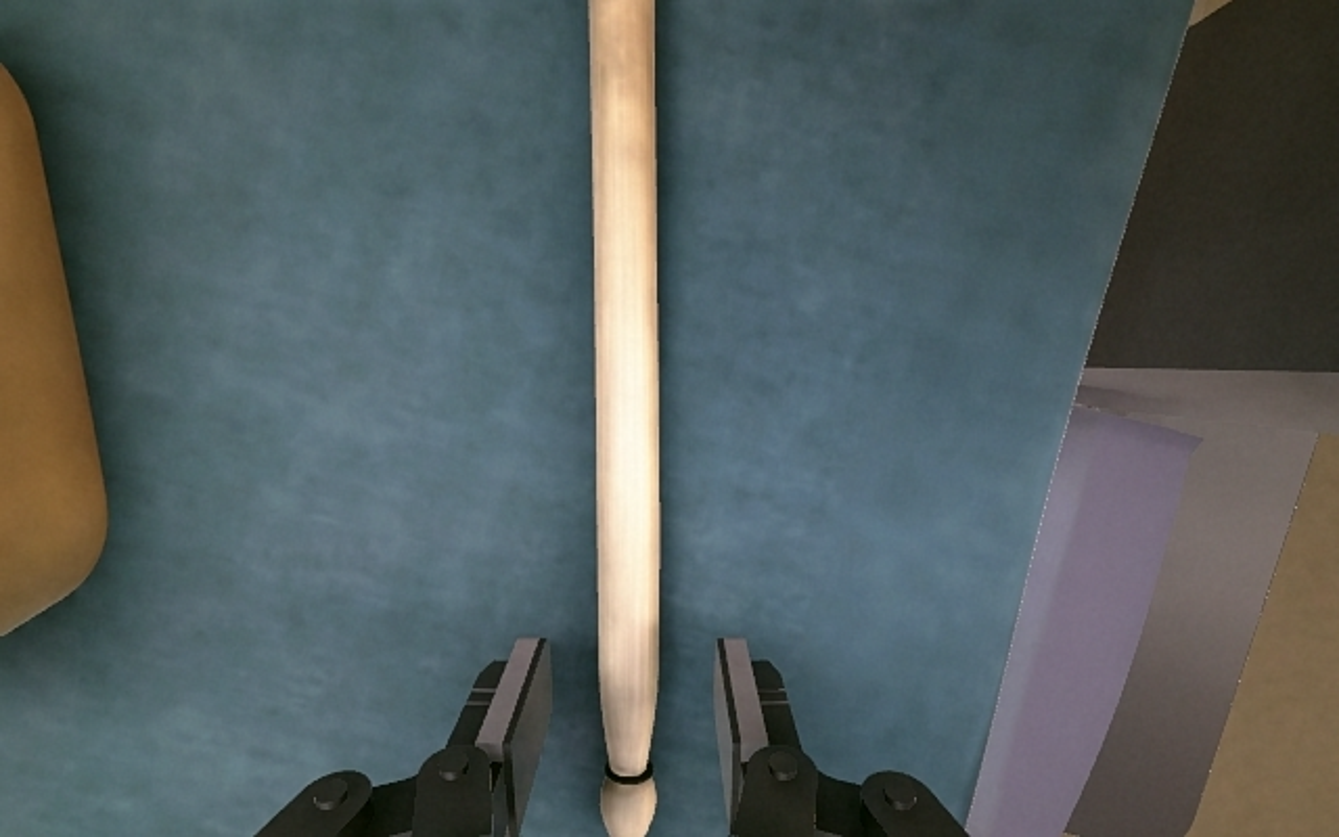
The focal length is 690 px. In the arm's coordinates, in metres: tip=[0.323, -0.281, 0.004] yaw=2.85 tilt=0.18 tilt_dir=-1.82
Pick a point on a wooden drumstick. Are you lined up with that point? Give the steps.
Wooden drumstick: at (622, 574)
Spot straight below the gripper: (632, 673)
Offset right in the image ~ -0.003 m
Offset up in the image ~ 0.024 m
Image right, in the arm's axes = (cos(yaw), sin(yaw)) = (cos(2.85), sin(2.85)) = (-0.958, 0.287)
Image up, in the arm's axes = (-sin(yaw), cos(yaw)) = (-0.287, -0.958)
Move = offset right * image right + offset up * image up = -0.003 * (-0.958, 0.287) + 0.024 * (-0.287, -0.958) = (-0.004, -0.024) m
Target = tip + move = (0.323, -0.281) + (-0.004, -0.024) = (0.319, -0.305) m
Length of the move = sqrt((-0.004)**2 + (-0.024)**2) = 0.024 m
Lined up (within 0.02 m)? 0.024 >= 0.02, so no
